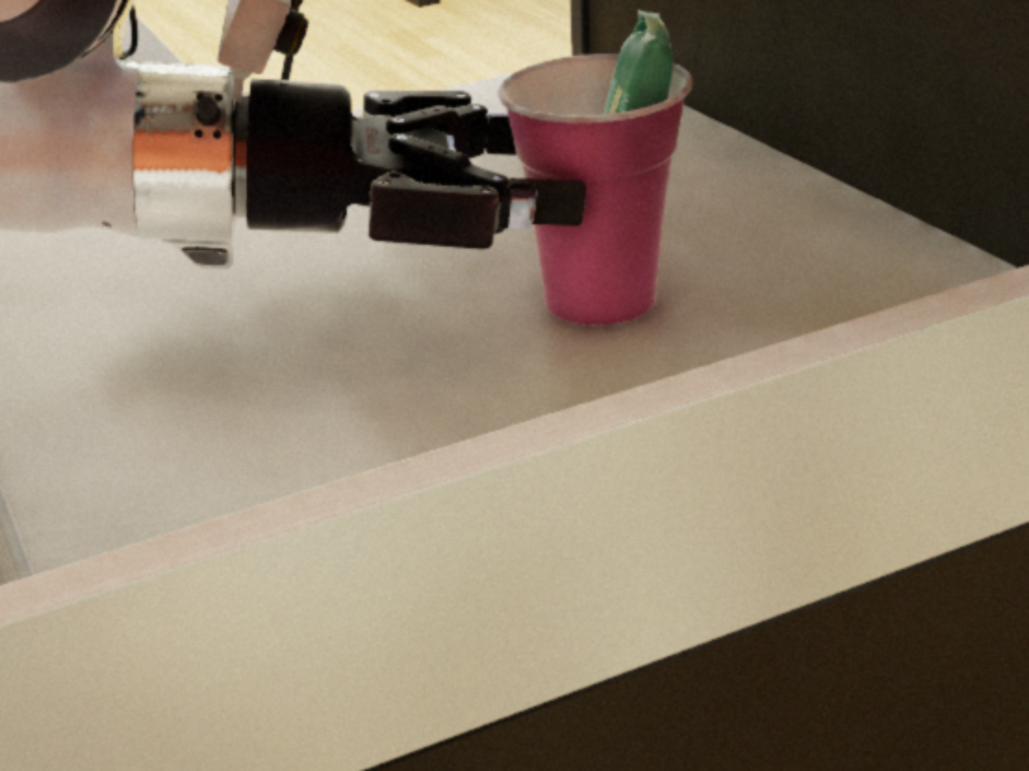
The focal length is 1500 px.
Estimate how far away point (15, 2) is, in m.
0.61
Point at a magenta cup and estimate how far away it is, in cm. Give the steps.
Location: (544, 104)
Opposite edges: (556, 315), (600, 53)
Size in pixels = sqrt((600 - 556)^2 + (315 - 53)^2) = 266 px
Physical size: about 13.6 cm
Depth = focal length * physical size / size in pixels = 1500 * 13.6 / 266 = 76.7 cm
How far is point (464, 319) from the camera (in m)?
0.79
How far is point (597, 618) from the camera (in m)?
0.53
